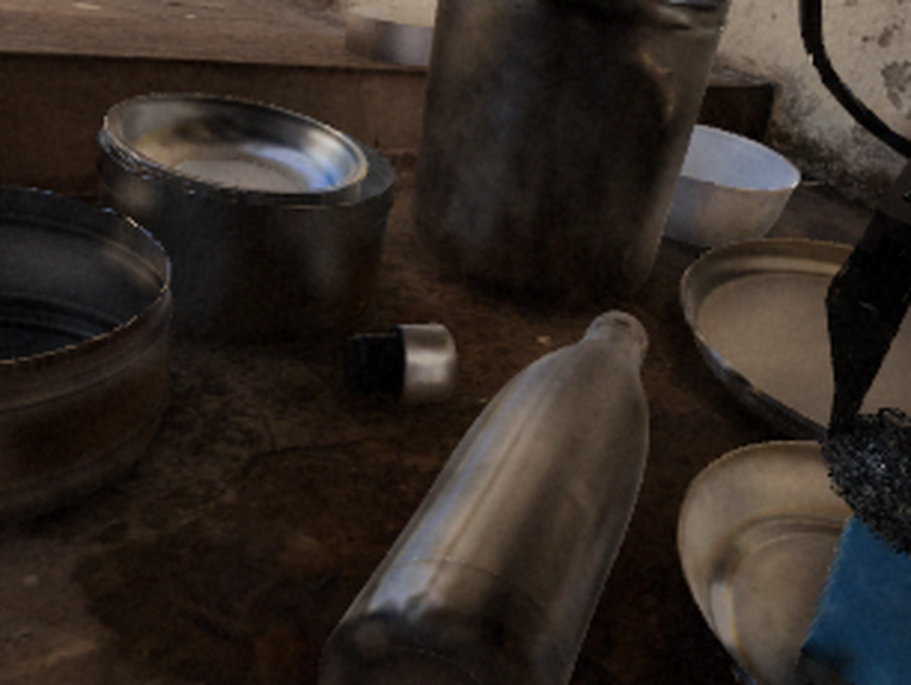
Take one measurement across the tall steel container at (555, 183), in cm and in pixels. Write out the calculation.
Actual size ~ 15.9 cm
Opposite edges: (425, 86), (687, 152)
Size in the image = sqrt((687 - 425)**2 + (152 - 86)**2) = 270 px
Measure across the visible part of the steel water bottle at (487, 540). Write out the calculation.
Actual size ~ 6.4 cm
Opposite edges: (413, 513), (604, 584)
Size in the image = sqrt((604 - 413)**2 + (584 - 513)**2) = 204 px
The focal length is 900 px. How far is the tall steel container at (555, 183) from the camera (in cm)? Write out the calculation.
Depth = focal length * actual size / size in the image = 900 * 15.9 / 270 = 53.0 cm
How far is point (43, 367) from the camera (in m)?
0.28
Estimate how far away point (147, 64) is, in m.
0.51
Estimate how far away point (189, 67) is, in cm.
52.8
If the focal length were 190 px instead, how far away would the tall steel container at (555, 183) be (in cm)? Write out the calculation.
Depth = focal length * actual size / size in the image = 190 * 15.9 / 270 = 11.2 cm
